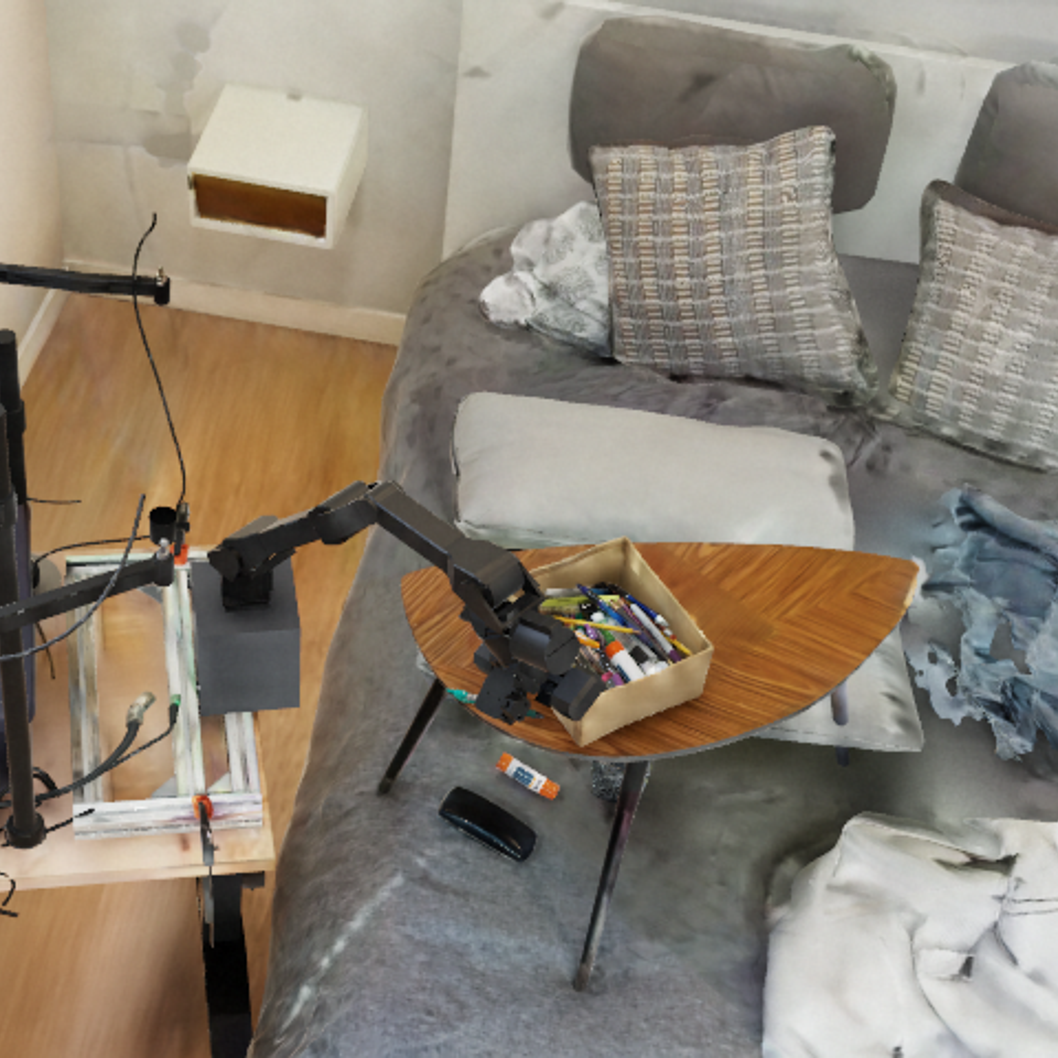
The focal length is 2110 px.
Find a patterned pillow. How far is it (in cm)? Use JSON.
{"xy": [704, 272], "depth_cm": 388.7}
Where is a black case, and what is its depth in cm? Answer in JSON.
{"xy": [466, 823], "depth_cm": 322.7}
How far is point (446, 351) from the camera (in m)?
4.022
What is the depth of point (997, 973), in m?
3.118
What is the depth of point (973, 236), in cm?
404.9
